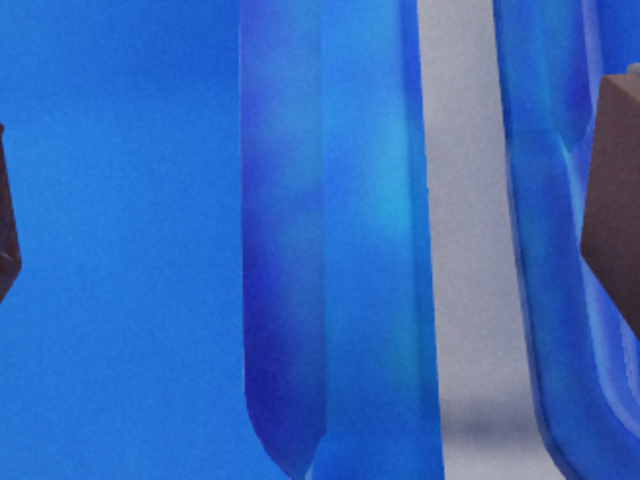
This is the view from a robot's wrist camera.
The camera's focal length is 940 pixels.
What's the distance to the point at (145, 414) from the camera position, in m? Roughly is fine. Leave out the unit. 0.17
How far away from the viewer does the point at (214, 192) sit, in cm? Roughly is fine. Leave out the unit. 18
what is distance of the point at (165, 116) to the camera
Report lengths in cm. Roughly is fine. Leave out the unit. 18
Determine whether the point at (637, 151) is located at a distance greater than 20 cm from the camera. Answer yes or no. no
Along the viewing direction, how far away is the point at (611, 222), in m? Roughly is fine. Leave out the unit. 0.09
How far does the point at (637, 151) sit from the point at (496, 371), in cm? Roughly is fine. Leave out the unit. 19
